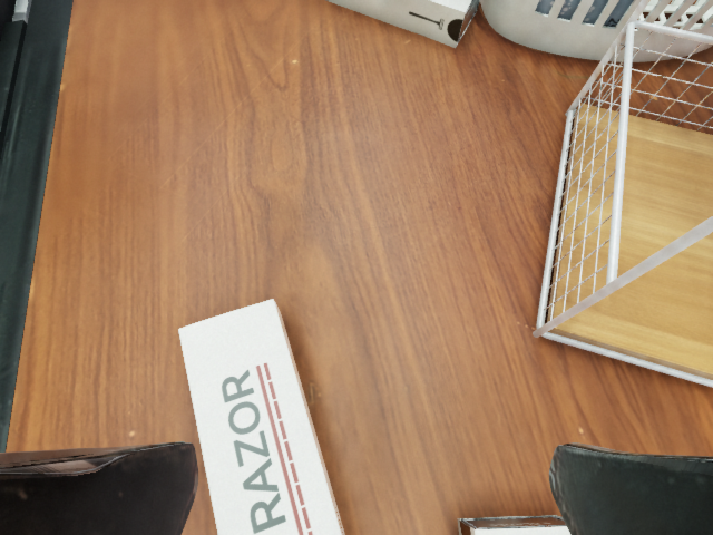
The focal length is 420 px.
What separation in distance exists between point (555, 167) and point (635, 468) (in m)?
0.307

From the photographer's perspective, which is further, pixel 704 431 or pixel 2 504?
pixel 704 431

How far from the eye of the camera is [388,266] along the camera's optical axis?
296 mm

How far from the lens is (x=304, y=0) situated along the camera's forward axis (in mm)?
401

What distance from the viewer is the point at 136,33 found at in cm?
37.8

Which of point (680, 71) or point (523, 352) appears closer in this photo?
point (523, 352)

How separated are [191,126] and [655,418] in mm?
385

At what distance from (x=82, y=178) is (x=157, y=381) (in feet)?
0.554

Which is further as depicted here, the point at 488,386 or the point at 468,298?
the point at 468,298

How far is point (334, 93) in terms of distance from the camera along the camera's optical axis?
35.7 cm

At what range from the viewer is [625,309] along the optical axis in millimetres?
270

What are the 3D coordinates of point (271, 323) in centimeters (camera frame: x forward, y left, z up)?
(24.3, 4.9, -3.2)

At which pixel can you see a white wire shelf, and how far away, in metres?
(644, 268), 0.178 metres

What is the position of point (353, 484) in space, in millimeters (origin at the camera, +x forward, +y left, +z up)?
(242, 2, -124)

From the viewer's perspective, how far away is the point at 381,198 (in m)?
0.317

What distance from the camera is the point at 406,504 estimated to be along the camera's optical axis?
0.784 feet

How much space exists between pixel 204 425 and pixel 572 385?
220mm

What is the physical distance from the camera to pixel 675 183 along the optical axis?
1.015ft

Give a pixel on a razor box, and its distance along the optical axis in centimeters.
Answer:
(283, 472), 21.3 centimeters
